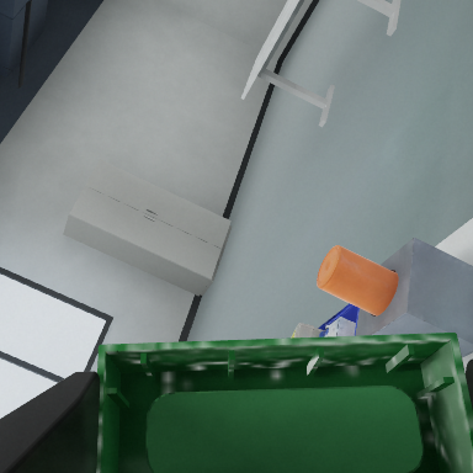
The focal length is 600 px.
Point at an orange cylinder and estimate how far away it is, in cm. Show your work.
Position in the image: (346, 275)
Edge pixels: (321, 263), (392, 297)
Size in pixels = √((392 − 321)² + (297 − 263)²) = 79 px
Physical size ≈ 7.7 cm
Distance from the camera = focal length × physical size / size in pixels = 600 × 7.7 / 79 = 58.5 cm
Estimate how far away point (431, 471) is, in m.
0.114
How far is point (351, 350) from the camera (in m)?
0.111
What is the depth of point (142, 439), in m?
0.118
